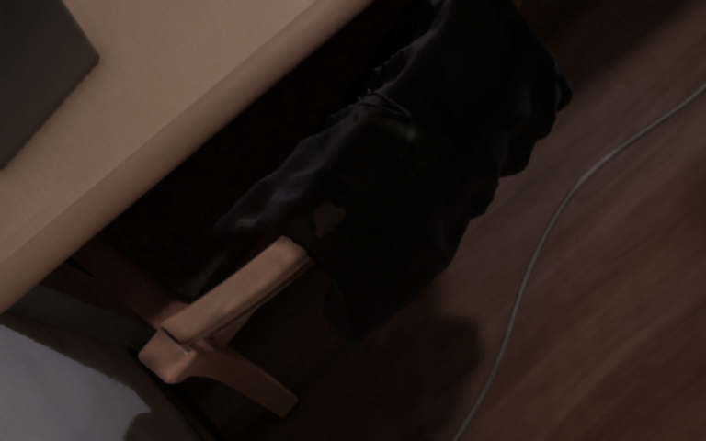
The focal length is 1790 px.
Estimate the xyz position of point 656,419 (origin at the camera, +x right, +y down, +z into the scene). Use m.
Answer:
(0.359, 0.235, 2.109)

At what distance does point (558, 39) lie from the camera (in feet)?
7.18

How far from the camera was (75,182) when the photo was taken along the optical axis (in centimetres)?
140.7

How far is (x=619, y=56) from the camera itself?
2.18 m

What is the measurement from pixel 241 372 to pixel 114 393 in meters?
0.21

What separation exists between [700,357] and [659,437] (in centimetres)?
10.7

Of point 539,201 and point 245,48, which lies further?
point 539,201

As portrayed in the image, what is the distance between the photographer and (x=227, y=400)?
2.15 m

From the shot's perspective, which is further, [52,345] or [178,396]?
[178,396]

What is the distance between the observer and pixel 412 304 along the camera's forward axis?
2.15 metres

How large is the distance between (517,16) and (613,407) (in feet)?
3.02

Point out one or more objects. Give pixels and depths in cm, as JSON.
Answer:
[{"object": "black jacket", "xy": [409, 209], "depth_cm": 130.5}]

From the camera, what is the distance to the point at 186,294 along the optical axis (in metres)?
1.69

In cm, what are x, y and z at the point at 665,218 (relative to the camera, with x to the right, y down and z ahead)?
(37.5, -0.3, 214.4)

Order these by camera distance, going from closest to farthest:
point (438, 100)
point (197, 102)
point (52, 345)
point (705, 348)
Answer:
point (438, 100) < point (197, 102) < point (52, 345) < point (705, 348)

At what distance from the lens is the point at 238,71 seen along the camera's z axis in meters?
1.41

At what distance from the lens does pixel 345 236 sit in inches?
50.54

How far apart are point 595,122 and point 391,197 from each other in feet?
3.05
